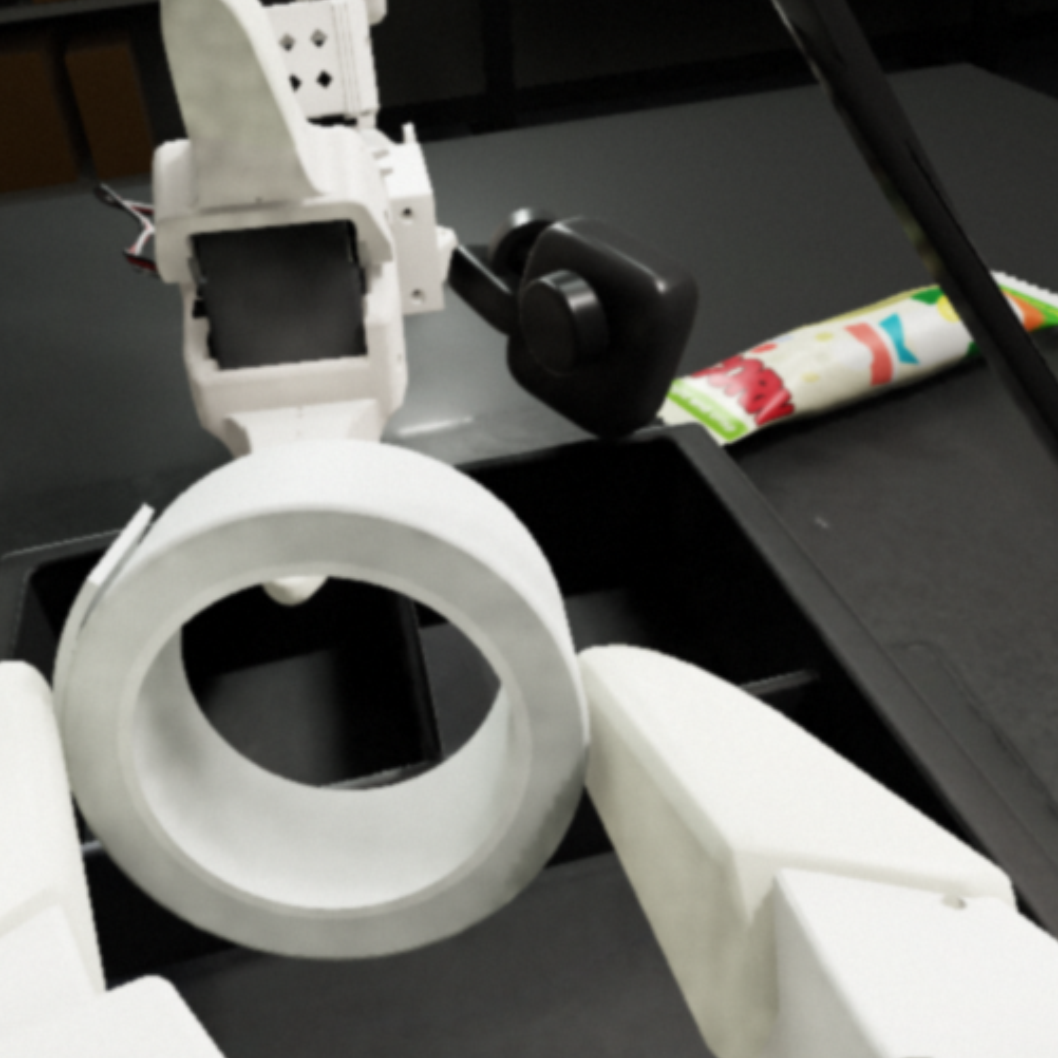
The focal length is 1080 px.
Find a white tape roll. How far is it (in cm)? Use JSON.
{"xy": [288, 864], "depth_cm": 10.7}
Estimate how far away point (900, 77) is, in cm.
63.2
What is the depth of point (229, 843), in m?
0.105
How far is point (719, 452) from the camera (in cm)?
25.2
